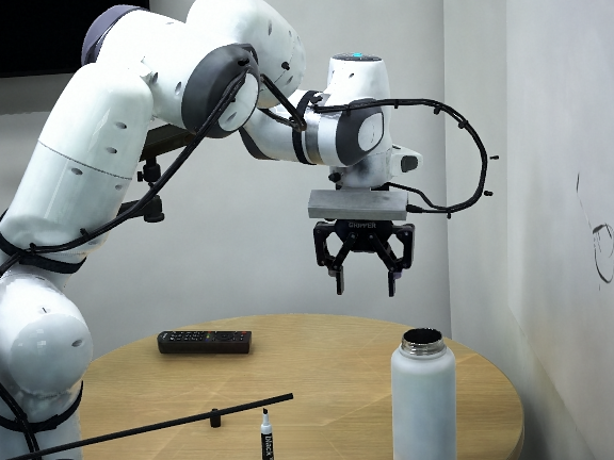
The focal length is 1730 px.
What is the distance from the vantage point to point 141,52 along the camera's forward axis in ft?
6.225

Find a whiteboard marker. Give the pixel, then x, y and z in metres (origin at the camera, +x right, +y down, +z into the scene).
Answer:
[265, 442], at (-0.059, 0.305, 2.476)

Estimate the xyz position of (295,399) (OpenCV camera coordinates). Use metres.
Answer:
(-0.018, 0.271, 2.753)

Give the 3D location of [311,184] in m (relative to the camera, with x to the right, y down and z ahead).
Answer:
(0.009, -0.087, 3.303)

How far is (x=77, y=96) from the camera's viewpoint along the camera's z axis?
1837 millimetres

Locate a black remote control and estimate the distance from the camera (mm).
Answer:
(223, 339), 2914 mm

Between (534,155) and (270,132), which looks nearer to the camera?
(270,132)

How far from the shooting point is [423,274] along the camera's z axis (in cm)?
339.5

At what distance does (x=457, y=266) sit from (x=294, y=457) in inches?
32.45

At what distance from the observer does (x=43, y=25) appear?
3043 millimetres

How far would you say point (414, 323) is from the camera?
11.252 feet

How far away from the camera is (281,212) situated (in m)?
3.316

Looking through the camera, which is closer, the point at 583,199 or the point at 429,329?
the point at 583,199

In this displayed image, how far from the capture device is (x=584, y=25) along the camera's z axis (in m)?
2.144

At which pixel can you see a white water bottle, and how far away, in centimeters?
(423, 348), 238.5 centimeters

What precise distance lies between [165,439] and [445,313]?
0.939 meters

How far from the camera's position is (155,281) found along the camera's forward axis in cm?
333.7

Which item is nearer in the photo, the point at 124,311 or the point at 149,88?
the point at 149,88

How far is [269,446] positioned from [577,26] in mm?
755

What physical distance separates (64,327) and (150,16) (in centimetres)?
37.5
